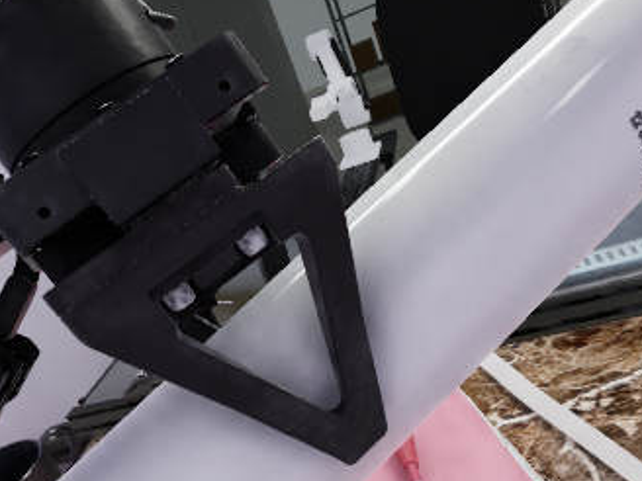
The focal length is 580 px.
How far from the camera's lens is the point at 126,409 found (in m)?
0.665

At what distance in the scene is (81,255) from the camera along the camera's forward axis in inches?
5.48

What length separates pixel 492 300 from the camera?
6.40 inches

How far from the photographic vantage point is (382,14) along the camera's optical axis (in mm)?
1846

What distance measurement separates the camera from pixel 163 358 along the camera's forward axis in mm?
123

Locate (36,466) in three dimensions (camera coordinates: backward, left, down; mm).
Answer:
(-446, 227, 182)

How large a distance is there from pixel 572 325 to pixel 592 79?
380 mm

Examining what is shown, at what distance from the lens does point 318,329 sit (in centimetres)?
15.5

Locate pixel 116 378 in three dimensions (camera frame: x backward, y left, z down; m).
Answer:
(-0.746, 0.268, 0.185)

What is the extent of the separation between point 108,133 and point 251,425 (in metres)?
0.078

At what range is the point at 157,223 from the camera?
119mm

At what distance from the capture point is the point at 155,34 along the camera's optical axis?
0.525 feet

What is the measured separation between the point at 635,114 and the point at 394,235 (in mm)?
80

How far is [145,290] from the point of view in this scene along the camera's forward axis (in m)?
0.118

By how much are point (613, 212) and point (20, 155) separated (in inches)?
6.54

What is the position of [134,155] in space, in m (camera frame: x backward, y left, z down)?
(-0.122, 0.038, -0.016)
